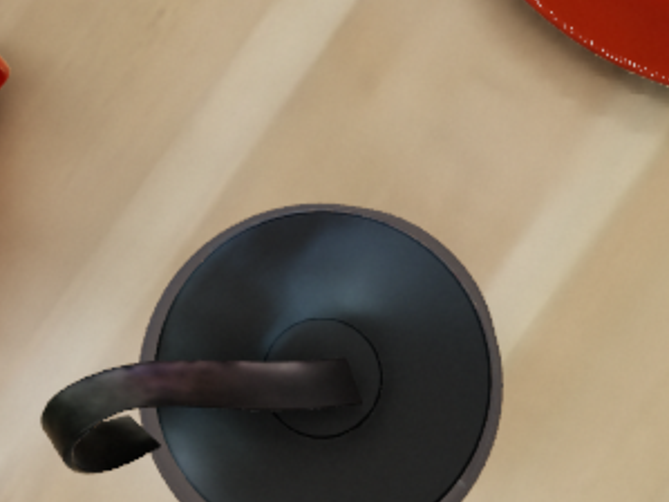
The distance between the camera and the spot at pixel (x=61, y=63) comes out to 0.471 metres.
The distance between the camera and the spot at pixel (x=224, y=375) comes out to 0.242 metres.
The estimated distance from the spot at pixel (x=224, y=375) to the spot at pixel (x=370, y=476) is 0.040 metres.
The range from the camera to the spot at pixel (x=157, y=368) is 0.237 metres.
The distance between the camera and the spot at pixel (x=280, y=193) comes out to 0.466 metres.
